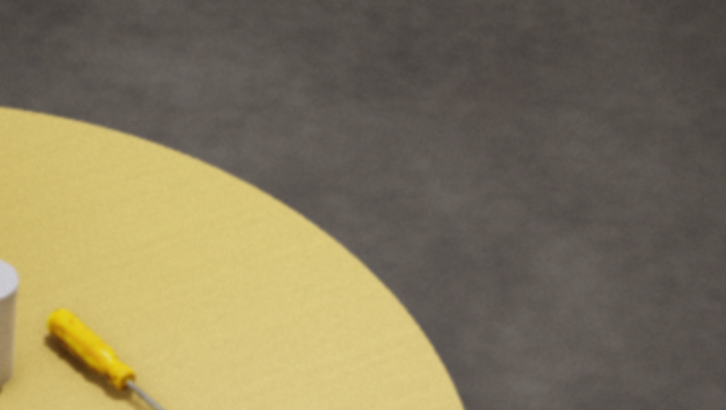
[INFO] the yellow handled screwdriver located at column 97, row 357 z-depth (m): 2.26
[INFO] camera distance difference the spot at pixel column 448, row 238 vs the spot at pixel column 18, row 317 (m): 1.35
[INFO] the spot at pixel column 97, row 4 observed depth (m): 4.01
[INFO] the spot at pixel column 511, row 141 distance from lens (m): 3.86
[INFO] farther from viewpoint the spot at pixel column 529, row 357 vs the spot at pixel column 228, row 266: spot at pixel column 529, row 357
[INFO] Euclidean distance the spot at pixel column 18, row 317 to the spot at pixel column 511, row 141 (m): 1.63
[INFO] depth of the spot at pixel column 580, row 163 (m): 3.84
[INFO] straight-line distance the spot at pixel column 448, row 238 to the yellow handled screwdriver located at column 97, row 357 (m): 1.45
